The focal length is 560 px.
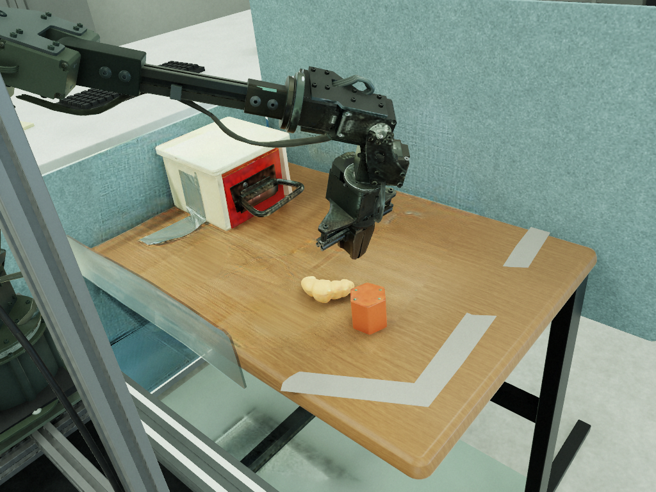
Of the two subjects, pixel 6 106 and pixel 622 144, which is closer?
pixel 6 106

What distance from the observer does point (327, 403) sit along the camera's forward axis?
1.802 feet

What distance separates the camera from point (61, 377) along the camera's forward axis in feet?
1.909

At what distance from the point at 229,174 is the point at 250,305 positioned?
0.221 meters

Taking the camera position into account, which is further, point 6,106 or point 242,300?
point 242,300

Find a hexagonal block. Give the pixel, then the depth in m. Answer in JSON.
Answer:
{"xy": [370, 308], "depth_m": 0.607}

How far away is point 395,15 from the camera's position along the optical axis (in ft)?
2.515

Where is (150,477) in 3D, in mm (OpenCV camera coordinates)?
(-112, 146, 357)

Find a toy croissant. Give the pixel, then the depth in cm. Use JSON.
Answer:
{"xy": [325, 287], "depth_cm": 66.3}

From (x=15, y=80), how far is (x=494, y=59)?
0.539 metres

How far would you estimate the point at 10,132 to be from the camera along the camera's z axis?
23.0cm

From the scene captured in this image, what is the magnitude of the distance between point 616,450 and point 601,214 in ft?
2.579

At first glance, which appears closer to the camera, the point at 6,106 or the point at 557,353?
the point at 6,106

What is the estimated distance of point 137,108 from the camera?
4.159ft

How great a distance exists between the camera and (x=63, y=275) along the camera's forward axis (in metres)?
0.271

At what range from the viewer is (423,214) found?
0.834 meters

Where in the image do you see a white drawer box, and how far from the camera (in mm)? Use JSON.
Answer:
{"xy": [193, 179], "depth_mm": 843}

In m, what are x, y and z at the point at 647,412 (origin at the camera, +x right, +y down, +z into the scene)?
(0.747, 0.389, 1.319)

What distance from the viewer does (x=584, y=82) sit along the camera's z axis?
64.3cm

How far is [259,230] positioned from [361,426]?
39.2 centimetres
